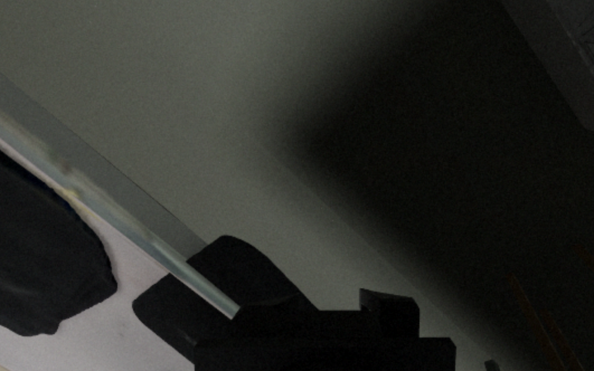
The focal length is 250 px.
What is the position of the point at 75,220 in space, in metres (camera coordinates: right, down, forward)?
(-0.242, 0.046, 0.344)

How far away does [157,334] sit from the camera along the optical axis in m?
0.43

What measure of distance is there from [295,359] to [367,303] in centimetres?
7.3

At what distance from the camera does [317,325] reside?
0.11 m

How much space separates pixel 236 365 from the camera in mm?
99

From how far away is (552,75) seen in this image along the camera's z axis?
0.57 metres

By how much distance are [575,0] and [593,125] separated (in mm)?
346

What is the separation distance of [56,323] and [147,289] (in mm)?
293

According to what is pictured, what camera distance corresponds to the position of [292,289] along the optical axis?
269mm

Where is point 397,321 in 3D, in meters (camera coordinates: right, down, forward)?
(0.055, 0.070, 0.115)

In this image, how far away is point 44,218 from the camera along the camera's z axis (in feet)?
1.17

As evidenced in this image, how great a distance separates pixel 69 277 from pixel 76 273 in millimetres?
25

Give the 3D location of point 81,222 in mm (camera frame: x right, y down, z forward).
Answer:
(-240, 49, 348)

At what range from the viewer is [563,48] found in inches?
18.10

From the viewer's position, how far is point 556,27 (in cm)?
44.0

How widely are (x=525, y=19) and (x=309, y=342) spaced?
0.83m

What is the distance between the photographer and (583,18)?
1.328 feet
